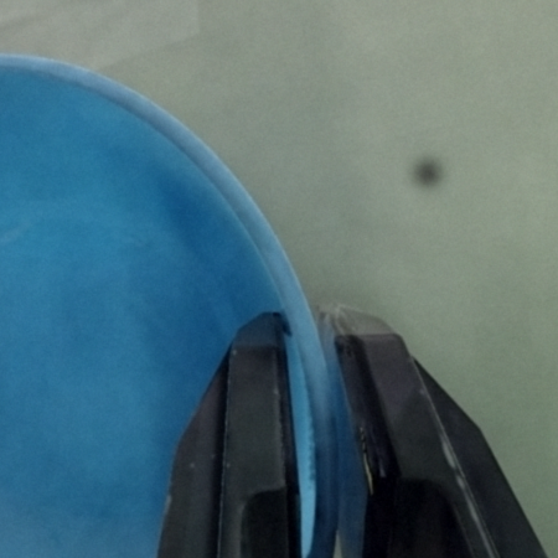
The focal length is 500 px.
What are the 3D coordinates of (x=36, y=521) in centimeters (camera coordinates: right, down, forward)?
(-6.5, 6.4, 13.4)

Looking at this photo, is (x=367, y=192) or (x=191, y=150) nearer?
(x=191, y=150)

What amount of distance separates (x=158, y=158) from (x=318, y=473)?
0.066 metres

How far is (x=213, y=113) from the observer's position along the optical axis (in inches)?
5.75

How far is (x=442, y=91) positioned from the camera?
0.132 meters

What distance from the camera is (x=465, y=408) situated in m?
0.127

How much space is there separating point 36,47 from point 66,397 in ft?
0.378

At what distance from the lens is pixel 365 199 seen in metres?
0.135

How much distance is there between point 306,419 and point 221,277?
0.136 ft

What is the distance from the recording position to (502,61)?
0.128 m

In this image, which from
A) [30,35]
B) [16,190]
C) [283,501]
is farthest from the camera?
[30,35]

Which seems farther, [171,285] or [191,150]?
[171,285]

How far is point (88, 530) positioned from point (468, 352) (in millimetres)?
108

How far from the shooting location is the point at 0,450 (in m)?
0.139

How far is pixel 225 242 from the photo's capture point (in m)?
0.113

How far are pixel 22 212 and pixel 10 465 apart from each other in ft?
0.230

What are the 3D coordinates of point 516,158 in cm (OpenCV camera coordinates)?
(5.9, -3.0, 12.7)

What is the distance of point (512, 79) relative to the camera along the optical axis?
128mm

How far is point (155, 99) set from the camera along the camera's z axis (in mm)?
151

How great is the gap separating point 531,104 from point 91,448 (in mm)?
146

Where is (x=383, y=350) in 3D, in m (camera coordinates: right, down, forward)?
(0.015, 0.010, 0.071)

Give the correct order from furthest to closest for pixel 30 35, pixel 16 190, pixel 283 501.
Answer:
pixel 30 35 > pixel 16 190 > pixel 283 501

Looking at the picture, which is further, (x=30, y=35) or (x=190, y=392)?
(x=30, y=35)
